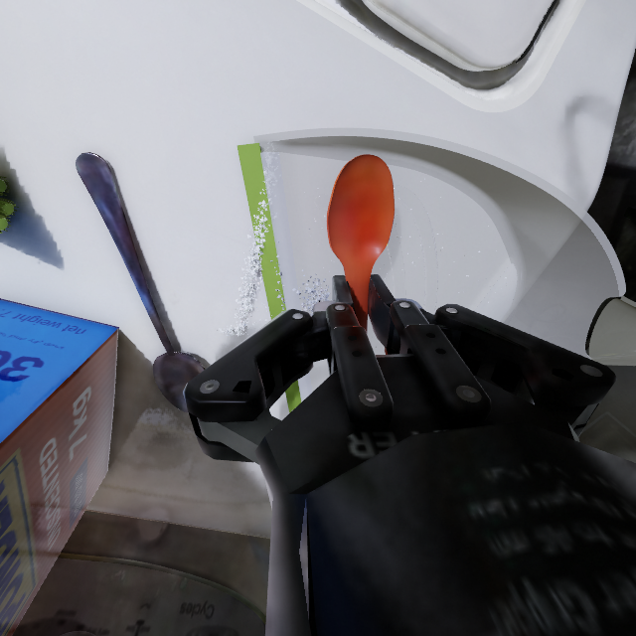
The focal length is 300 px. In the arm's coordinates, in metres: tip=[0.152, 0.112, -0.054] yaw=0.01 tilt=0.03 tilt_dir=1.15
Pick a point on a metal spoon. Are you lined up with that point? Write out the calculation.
Metal spoon: at (172, 364)
Spot straight below the gripper: (349, 278)
Gap right in the image ≈ -0.125 m
Gap up in the image ≈ -0.060 m
Image right, in the arm's axes = (cos(yaw), sin(yaw)) = (cos(0.01), sin(0.01)) = (1.000, 0.010)
Image up, in the arm's axes = (-sin(yaw), cos(yaw)) = (-0.010, 1.000)
Move = gap right * image right + gap up * image up = -0.125 * (1.000, 0.010) + (-0.060) * (-0.010, 1.000) = (-0.124, -0.061) m
New position = tip + move = (0.152, 0.112) + (-0.124, -0.061) = (0.028, 0.051) m
Distance to move = sqrt((-0.124)^2 + (-0.061)^2) = 0.138 m
Lined up (within 0.02 m)? 0.138 >= 0.02, so no
